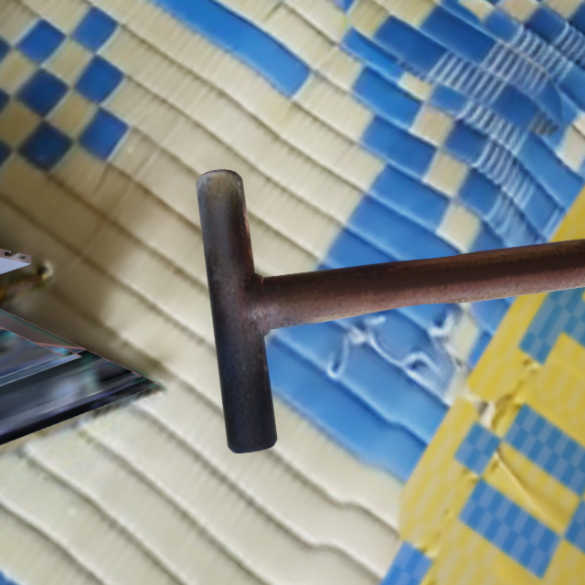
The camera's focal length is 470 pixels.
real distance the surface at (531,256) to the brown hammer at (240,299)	12 centimeters
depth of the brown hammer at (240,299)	18 centimeters
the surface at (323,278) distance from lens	19 centimeters
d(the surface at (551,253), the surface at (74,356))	19 centimeters
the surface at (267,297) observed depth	18 centimeters
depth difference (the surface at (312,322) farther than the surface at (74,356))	3 centimeters
